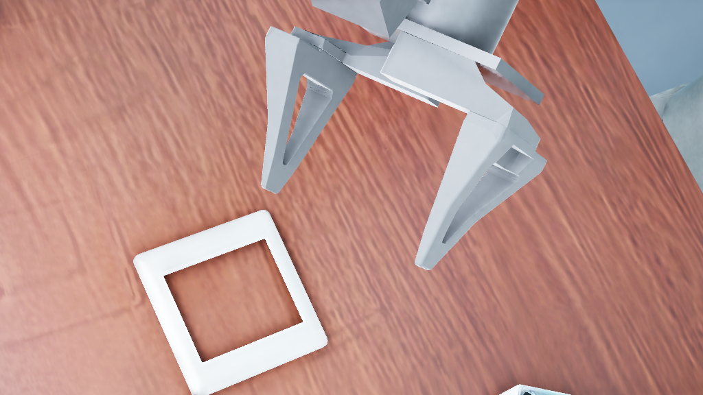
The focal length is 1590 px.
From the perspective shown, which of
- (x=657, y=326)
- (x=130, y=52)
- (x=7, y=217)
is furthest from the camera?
(x=657, y=326)

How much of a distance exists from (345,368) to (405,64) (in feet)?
0.771

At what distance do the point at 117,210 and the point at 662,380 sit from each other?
0.355m

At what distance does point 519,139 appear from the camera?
0.728 meters

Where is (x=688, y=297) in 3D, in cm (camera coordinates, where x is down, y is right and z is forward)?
(6.4, 21.5, 101.2)

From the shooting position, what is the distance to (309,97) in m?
0.809

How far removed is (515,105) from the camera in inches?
39.90

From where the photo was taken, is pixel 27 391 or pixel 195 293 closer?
pixel 27 391

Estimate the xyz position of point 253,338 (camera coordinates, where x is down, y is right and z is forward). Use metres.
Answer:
(0.079, -0.055, 0.893)

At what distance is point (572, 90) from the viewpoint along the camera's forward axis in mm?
1034

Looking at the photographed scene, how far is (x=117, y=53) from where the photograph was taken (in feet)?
3.025

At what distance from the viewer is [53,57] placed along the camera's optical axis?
906 mm

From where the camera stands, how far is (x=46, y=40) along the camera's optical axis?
0.908 meters

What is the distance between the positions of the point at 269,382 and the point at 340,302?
0.067 meters

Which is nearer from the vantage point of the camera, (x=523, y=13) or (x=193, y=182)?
(x=193, y=182)

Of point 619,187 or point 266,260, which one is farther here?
point 619,187

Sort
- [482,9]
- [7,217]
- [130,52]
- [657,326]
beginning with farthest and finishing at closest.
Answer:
[657,326]
[130,52]
[7,217]
[482,9]

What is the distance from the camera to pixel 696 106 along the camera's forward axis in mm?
1632

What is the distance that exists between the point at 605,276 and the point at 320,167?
196 mm

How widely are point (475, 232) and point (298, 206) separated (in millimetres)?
115

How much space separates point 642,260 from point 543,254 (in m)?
0.071

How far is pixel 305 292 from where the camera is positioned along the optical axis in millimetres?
907

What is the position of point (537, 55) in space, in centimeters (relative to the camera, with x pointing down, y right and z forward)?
(-9.3, 12.1, 103.3)
